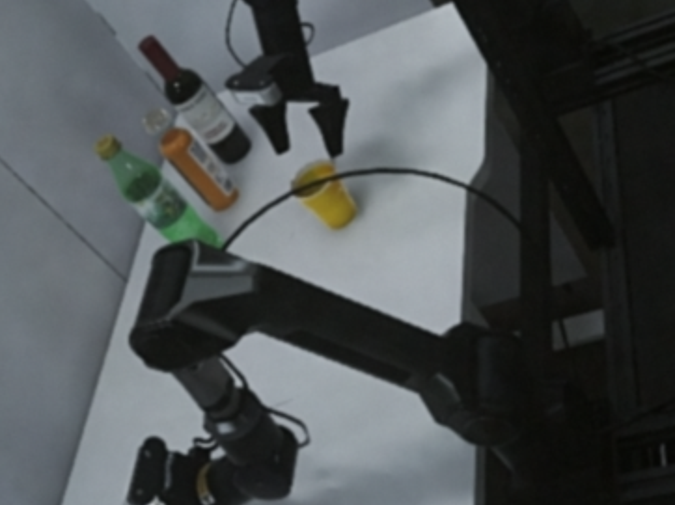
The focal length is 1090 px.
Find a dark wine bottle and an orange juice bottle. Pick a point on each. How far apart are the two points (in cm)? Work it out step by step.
Dark wine bottle: at (209, 122), depth ~ 166.7 cm
Orange juice bottle: at (194, 164), depth ~ 159.6 cm
Difference across the image ~ 7.6 cm
Depth difference = 166.7 - 159.6 = 7.1 cm
Total distance = sqrt(difference across the image**2 + depth difference**2) = sqrt(7.6**2 + 7.1**2) = 10.4 cm
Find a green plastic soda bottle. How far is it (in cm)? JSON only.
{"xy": [131, 174], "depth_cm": 146.5}
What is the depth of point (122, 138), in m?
1.762
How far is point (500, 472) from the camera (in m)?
2.076
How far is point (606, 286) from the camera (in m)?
1.237
